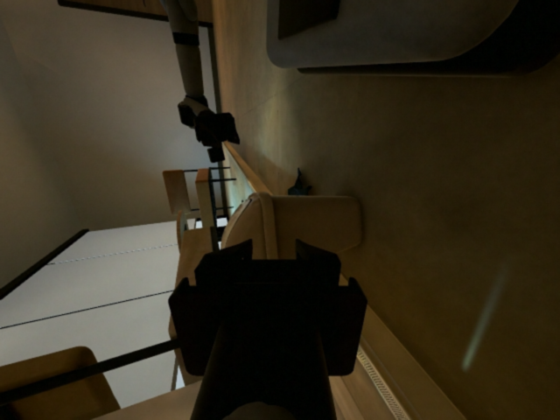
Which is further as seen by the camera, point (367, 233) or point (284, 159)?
point (284, 159)

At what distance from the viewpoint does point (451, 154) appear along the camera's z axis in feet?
0.993

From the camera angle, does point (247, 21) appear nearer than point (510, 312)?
No

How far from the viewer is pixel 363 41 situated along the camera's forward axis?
0.677 ft

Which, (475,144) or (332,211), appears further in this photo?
(332,211)

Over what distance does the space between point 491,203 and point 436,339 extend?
25.9cm

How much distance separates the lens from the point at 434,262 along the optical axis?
0.347 metres

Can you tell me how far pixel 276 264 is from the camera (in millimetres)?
123

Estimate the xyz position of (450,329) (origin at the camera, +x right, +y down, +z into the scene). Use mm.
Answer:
(285, 200, 336)

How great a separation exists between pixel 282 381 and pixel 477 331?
392 mm

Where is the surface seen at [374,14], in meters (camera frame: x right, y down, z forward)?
(0.086, -0.176, 0.181)

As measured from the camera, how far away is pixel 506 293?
263 mm

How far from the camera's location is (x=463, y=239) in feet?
0.991

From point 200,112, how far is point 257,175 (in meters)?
1.047

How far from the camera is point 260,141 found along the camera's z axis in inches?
54.49

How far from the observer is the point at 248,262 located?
0.407 feet

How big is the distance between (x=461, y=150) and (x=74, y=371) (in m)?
0.856

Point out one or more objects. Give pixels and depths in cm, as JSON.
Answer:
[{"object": "blue cloth", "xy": [298, 189], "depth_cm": 73.3}]
